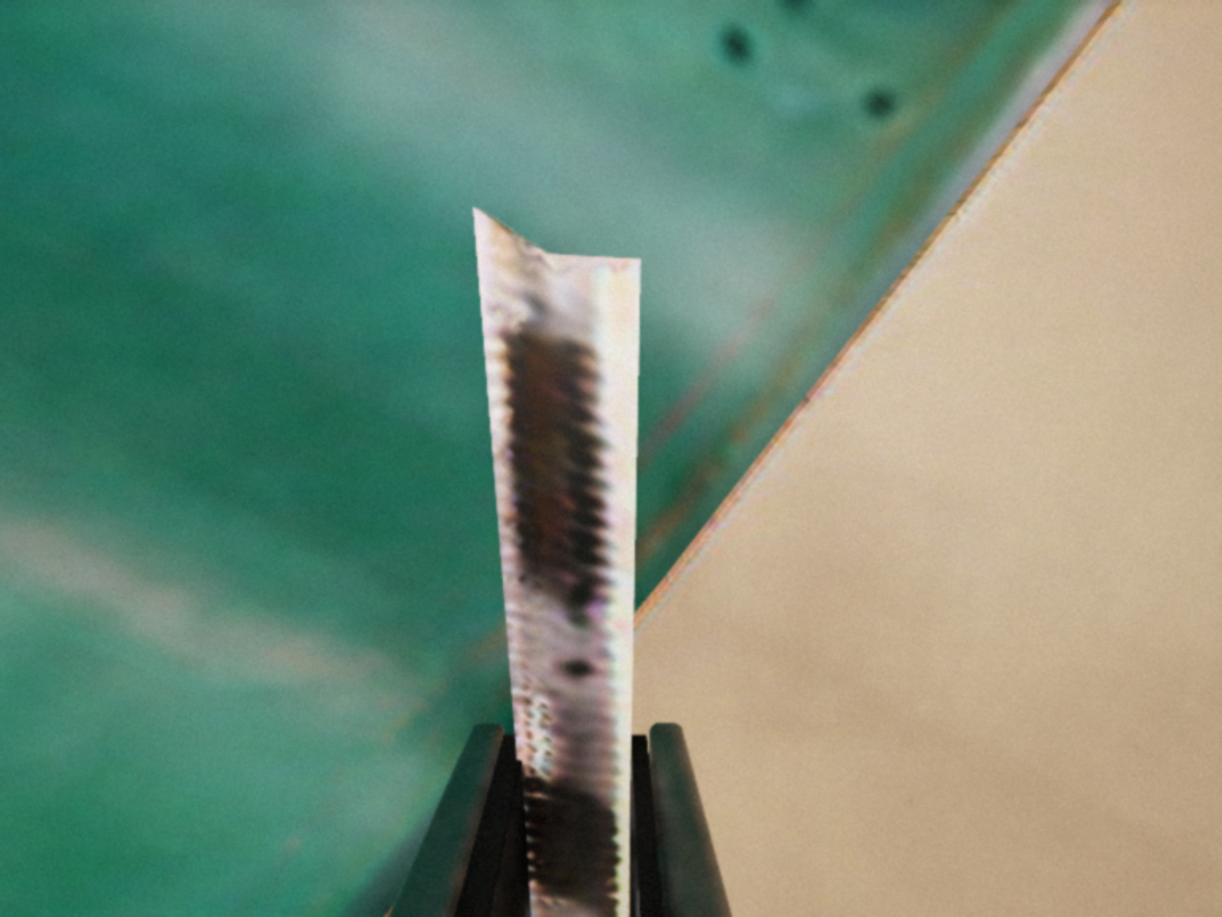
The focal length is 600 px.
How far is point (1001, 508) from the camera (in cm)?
12.0
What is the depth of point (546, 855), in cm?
7.5
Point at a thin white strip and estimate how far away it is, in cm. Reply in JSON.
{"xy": [591, 316], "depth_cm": 5.4}
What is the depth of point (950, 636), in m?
0.129
